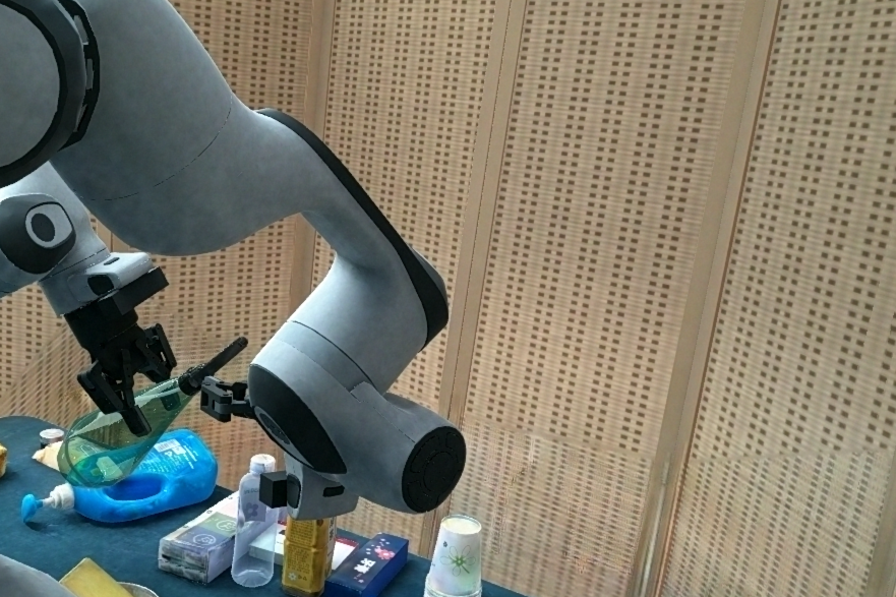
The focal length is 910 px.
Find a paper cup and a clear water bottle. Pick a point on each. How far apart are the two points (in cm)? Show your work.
Paper cup: pixel (446, 578), depth ≈ 118.3 cm
Clear water bottle: pixel (264, 522), depth ≈ 120.8 cm
Difference across the image ≈ 24.7 cm
Depth difference = 120.8 - 118.3 = 2.5 cm
Straight-line distance = √(difference across the image² + depth difference²) = √(24.7² + 2.5²) = 24.8 cm
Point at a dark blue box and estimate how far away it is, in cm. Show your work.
Position in the image: (357, 574)
Opposite edges: (351, 556), (382, 590)
Size in pixels = √((382 - 351)² + (590 - 556)²) = 46 px
Physical size ≈ 6.1 cm
Distance = focal length · physical size / size in pixels = 910 · 6.1 / 46 = 120.7 cm
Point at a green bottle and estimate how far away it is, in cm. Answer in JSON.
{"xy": [82, 456], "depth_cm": 113.1}
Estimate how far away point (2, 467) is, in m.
1.463
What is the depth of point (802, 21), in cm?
139.0
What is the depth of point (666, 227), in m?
1.596
